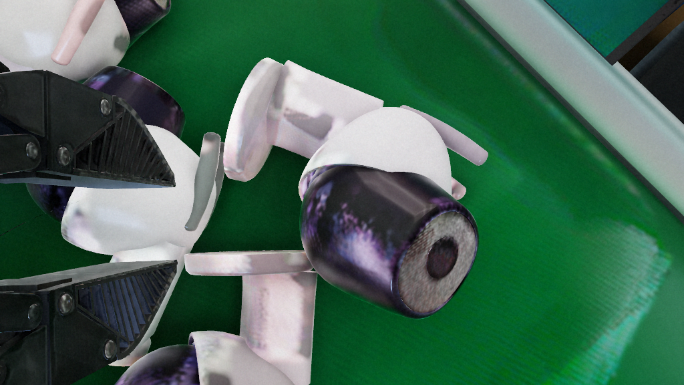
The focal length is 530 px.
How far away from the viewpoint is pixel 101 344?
0.142 m

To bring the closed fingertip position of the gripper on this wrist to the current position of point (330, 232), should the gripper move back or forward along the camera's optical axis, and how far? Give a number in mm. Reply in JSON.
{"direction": "forward", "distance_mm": 73}

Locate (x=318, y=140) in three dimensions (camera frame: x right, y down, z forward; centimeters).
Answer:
(-1.4, -3.1, 31.8)

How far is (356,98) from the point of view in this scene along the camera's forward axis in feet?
1.035

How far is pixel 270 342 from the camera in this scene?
299 mm

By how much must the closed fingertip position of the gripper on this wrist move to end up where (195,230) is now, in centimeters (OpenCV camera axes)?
(-1.5, 1.1, 12.0)

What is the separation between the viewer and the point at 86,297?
0.452ft

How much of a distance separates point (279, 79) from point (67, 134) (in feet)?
0.644

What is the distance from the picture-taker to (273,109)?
0.314 meters

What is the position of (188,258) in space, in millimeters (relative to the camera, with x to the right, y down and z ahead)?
(-87, 37, 298)

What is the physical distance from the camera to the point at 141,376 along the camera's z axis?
10.85 inches

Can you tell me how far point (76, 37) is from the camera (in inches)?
11.64

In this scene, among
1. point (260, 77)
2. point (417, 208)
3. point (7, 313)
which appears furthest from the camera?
point (260, 77)

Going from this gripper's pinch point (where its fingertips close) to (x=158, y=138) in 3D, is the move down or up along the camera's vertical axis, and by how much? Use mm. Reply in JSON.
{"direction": "up", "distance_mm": 44}

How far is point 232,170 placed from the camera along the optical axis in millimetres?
311

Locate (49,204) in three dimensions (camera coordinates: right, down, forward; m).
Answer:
(-0.165, 0.007, 0.297)

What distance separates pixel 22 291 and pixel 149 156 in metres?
0.066

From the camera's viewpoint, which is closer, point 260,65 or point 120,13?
point 260,65

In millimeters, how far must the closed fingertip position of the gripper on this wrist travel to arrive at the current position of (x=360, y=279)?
107

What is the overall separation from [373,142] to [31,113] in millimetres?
183

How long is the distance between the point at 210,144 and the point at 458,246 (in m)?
0.154

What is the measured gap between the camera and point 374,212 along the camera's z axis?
25.6 cm

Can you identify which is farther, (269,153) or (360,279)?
(269,153)

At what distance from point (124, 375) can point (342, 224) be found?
5.75 inches

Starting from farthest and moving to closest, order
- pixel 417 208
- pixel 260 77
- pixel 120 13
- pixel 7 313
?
pixel 120 13, pixel 260 77, pixel 417 208, pixel 7 313

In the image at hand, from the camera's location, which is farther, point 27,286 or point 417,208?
point 417,208

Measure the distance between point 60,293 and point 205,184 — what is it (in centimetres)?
18.7
